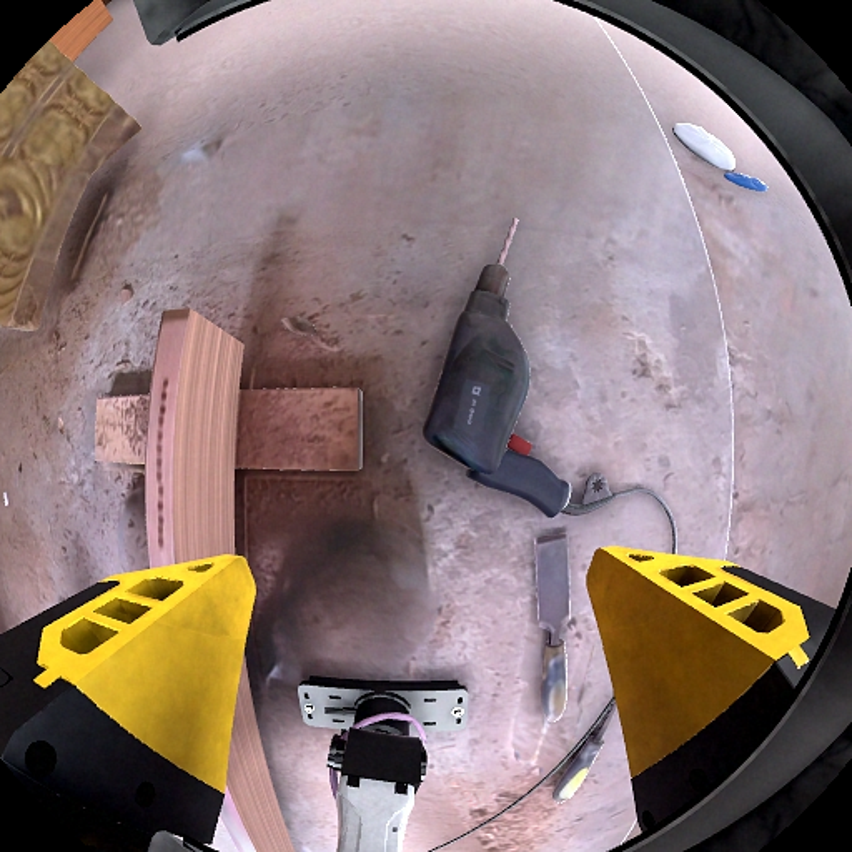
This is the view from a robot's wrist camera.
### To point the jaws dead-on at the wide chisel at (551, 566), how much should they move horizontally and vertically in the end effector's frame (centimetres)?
Right by 15 centimeters; down by 22 centimeters

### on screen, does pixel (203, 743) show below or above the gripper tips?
Below

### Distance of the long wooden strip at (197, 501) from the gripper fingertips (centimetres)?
About 27 centimeters

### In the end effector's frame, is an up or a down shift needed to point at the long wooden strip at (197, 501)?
Down

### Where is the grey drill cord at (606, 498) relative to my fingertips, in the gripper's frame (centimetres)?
Right by 22 centimeters; down by 16 centimeters; forward by 24 centimeters

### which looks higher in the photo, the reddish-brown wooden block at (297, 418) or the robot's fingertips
The reddish-brown wooden block at (297, 418)

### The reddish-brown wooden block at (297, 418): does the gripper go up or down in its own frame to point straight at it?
Down

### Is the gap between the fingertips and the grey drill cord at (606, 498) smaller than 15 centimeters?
No

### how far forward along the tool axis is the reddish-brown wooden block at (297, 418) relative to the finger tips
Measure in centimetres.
About 27 centimeters

